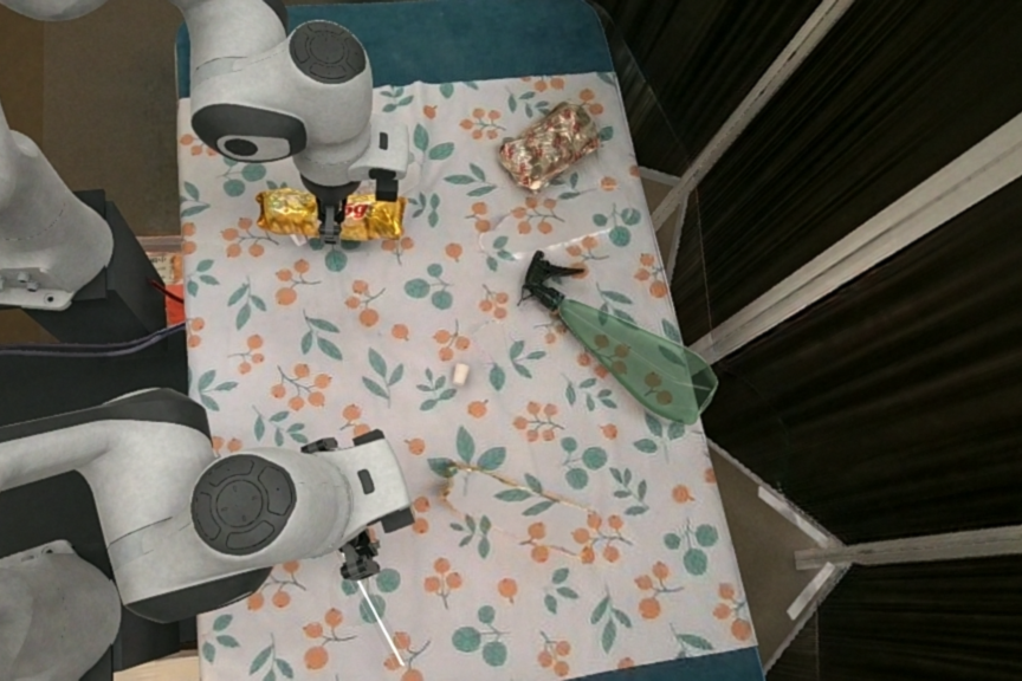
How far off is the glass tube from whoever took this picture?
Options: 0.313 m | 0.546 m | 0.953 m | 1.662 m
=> 0.953 m
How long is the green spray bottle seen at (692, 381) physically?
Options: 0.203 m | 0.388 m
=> 0.203 m
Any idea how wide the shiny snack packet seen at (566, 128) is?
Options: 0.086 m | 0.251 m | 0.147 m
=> 0.086 m
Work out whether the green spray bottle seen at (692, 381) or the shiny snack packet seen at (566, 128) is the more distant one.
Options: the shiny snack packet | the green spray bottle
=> the shiny snack packet
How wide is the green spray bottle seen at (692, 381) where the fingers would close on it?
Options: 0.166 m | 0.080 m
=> 0.080 m
